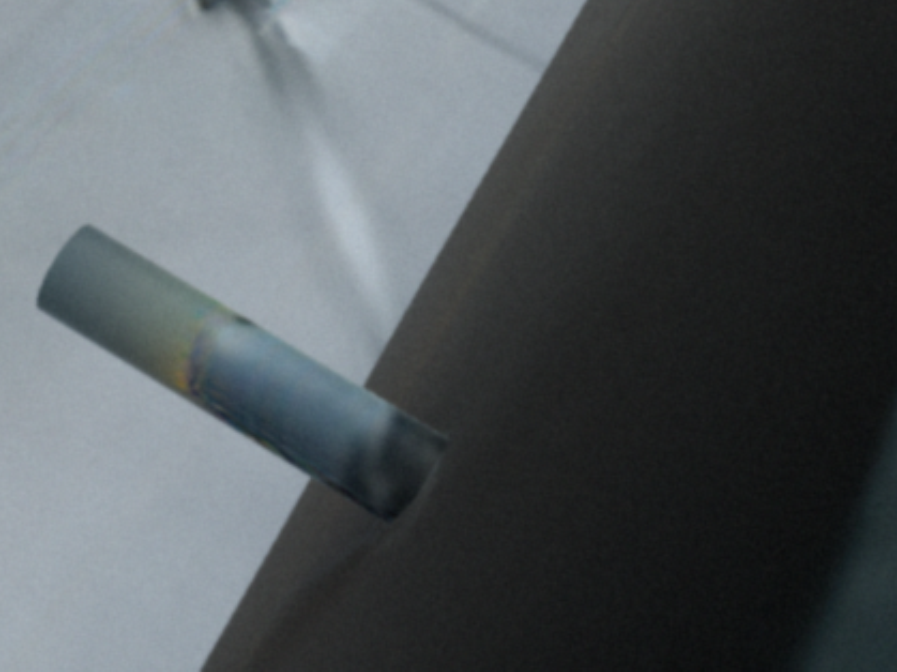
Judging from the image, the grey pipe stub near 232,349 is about 3.5 in long.
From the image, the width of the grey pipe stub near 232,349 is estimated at 0.8 in.
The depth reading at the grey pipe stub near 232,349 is 13.1 in.
